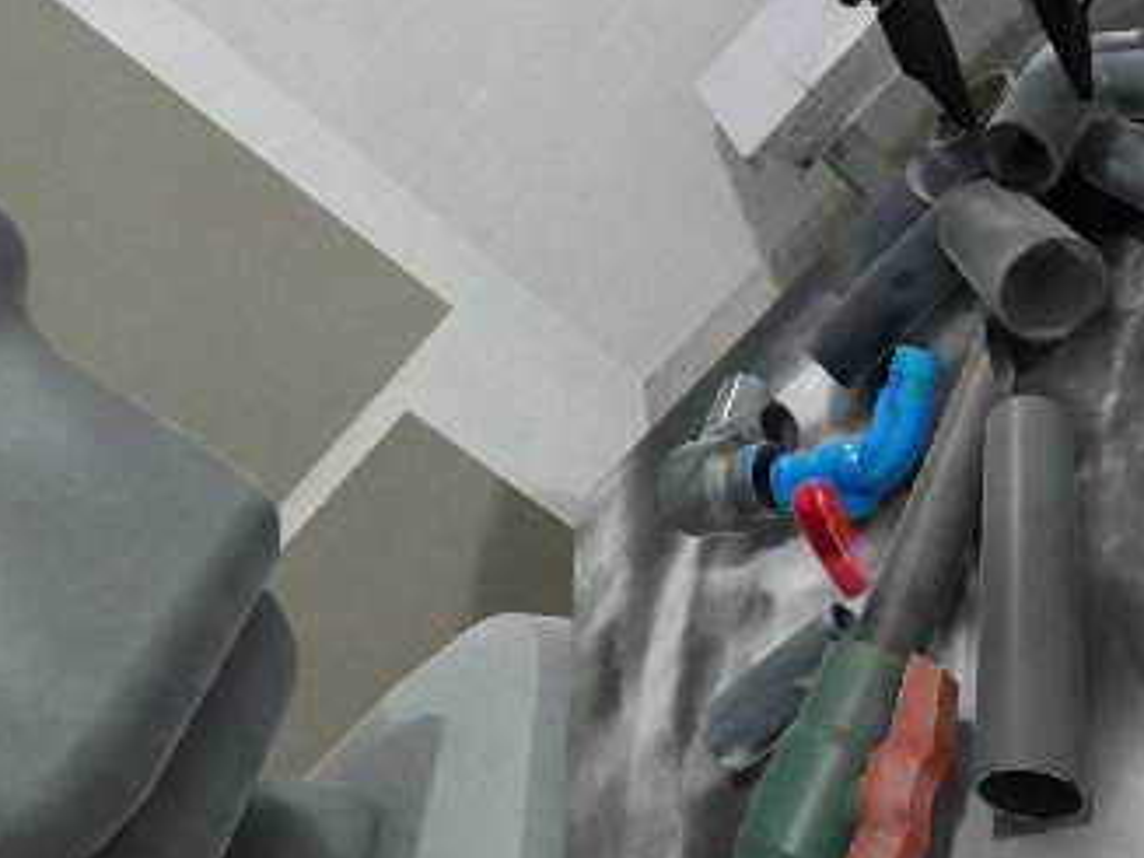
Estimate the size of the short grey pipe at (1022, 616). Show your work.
True size ≈ 12.5 cm
Edge pixels: (1012, 395), (1033, 818)
Size in the image = √((1033 − 1012)² + (818 − 395)²) = 424 px
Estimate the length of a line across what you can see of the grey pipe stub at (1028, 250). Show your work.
True size ≈ 3.8 cm
Edge pixels: (983, 297), (1059, 220)
Size in the image = √((1059 − 983)² + (297 − 220)²) = 108 px
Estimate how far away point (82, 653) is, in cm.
31.6
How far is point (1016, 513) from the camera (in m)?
0.27
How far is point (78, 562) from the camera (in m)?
0.34
